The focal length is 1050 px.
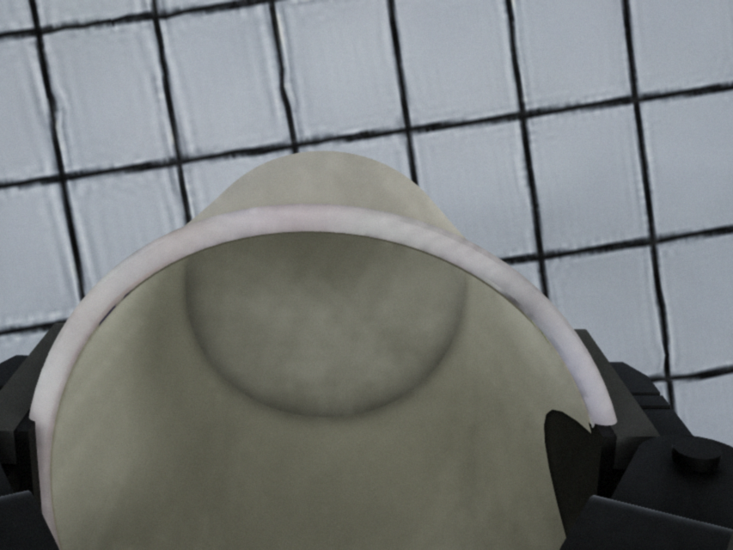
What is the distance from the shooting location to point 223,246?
194mm

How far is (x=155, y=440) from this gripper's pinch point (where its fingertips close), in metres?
0.030

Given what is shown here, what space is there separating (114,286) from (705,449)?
2.54 inches

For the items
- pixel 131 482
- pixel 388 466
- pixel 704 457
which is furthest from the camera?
pixel 388 466

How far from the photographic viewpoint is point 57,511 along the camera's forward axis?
0.123 metres

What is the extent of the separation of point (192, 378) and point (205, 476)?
0.022 metres

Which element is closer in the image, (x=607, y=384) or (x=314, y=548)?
(x=607, y=384)

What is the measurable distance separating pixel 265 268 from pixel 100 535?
7.0 cm

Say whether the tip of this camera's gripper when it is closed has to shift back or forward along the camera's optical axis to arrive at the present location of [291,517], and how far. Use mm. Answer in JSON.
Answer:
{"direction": "forward", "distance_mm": 21}

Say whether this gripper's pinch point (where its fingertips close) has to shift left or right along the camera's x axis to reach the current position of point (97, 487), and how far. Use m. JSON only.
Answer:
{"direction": "left", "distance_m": 0.029}

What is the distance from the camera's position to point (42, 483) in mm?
120

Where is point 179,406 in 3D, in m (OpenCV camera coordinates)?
(-0.032, 0.022, 0.179)

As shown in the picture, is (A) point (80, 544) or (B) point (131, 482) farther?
(B) point (131, 482)

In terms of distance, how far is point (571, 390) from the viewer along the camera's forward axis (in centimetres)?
12.4

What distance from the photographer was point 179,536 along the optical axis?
0.157m

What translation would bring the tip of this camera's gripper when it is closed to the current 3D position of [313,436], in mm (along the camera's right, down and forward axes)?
(-3, 14, 45)

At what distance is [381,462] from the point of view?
18.7 cm

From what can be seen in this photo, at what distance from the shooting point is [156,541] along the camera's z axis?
5.94 inches

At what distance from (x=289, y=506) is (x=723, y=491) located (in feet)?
0.294

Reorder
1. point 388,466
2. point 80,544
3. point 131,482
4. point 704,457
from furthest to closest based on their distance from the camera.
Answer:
1. point 388,466
2. point 131,482
3. point 80,544
4. point 704,457

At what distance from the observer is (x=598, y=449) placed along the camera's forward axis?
11.9cm

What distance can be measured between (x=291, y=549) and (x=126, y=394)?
38 mm

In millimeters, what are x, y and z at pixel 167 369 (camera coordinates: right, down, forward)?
(-34, 16, 178)

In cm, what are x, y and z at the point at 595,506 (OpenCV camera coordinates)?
(2.0, 2.0, 9.1)

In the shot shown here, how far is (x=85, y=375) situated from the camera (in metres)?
0.127

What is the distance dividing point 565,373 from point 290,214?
0.038m

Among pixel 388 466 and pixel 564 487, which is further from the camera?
pixel 388 466
